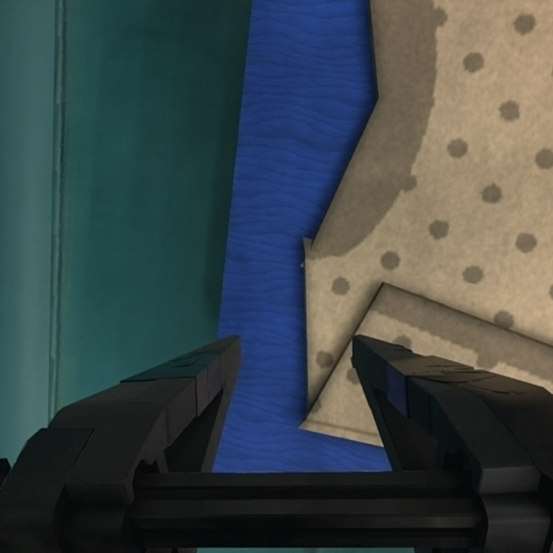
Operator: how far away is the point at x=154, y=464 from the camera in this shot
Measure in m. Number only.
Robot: 0.094
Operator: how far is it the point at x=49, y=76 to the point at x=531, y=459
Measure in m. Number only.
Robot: 0.378
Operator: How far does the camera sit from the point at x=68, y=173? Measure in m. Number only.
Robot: 0.333
